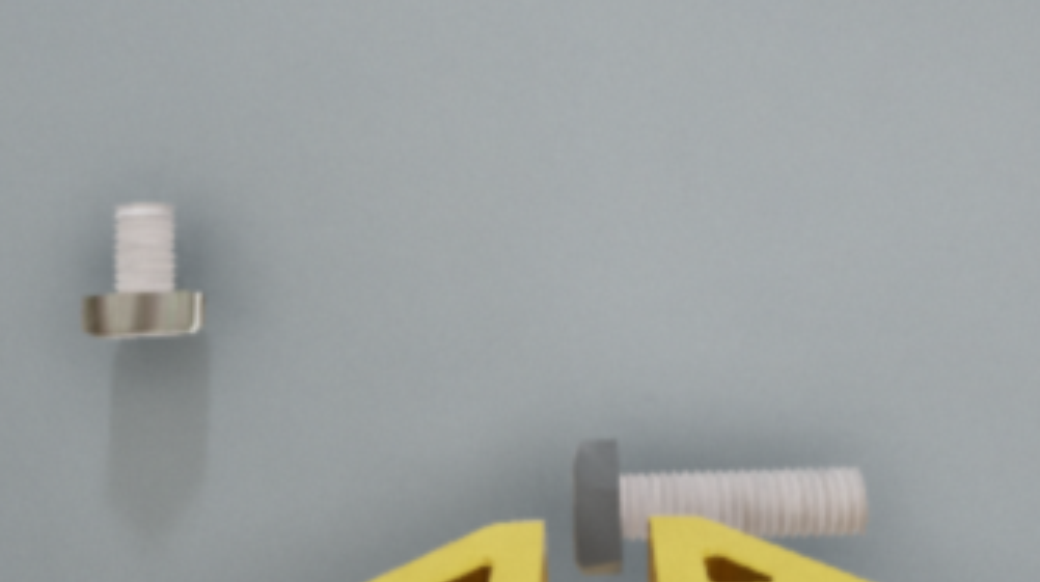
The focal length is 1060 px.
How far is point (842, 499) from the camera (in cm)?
9.0
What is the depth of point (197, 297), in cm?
10.8
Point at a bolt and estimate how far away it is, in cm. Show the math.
Location: (780, 515)
Opposite edges: (573, 507), (865, 507)
Apparent size = 865 - 573 = 292 px
Real size ≈ 2.5 cm
Depth = focal length · real size / apparent size = 1060 · 2.5 / 292 = 9.1 cm
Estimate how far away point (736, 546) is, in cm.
8.2
